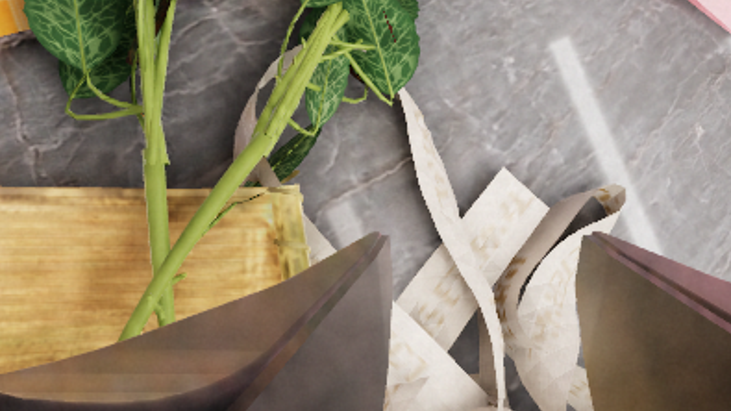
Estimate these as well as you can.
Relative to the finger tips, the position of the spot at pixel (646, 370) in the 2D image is lower.
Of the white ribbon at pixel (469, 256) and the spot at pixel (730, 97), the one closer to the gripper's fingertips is the white ribbon.
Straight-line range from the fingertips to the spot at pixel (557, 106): 8.8 in.
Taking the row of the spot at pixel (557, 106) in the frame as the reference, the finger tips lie below it.
